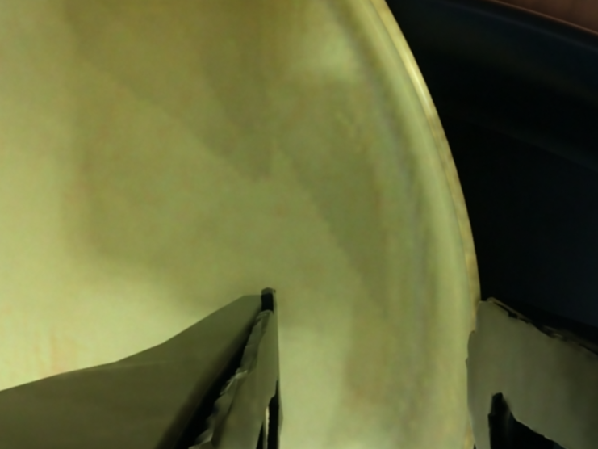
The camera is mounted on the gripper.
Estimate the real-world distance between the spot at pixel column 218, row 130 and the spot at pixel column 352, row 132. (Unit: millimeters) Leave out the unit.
21
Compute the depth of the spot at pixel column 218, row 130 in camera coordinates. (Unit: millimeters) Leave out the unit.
122
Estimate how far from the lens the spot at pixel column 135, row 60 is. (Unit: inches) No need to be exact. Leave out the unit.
5
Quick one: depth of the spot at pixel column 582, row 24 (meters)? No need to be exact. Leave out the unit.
0.12
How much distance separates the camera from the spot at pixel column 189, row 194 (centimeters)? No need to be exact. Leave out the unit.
13
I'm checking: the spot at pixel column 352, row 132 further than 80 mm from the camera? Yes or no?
Yes
